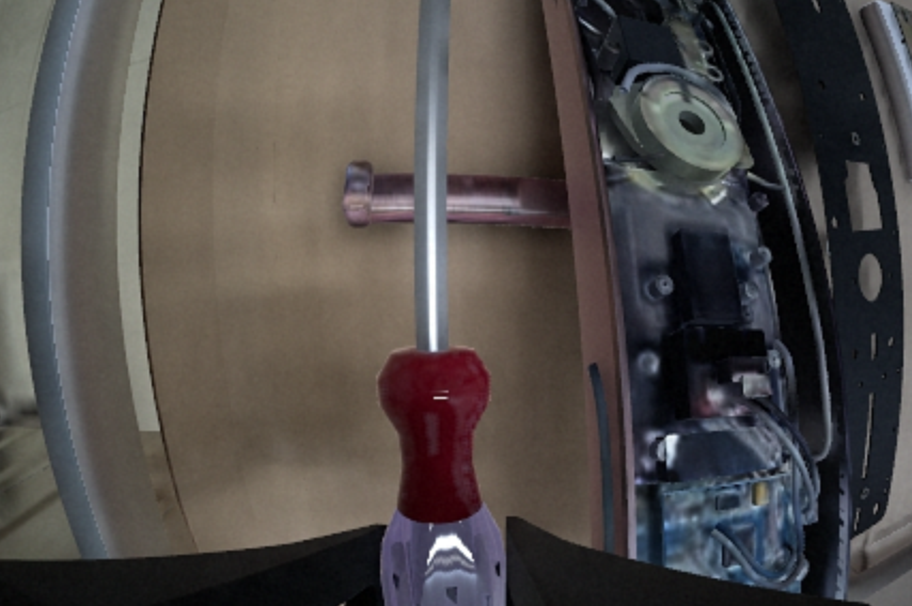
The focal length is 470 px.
Along the gripper's forward direction, how far do the fingertips have left to the metal plate at pixel x=910, y=41?
5.4in
how much sideways and how much vertical for the gripper to target the metal plate at pixel x=910, y=41
right 12.0in, then up 9.9in
Please say distance from gripper finger tip until the black metal back plate at pixel x=819, y=35.
12.0in
What is the fingertip distance to the white rectangular box at pixel x=906, y=88?
15.3in
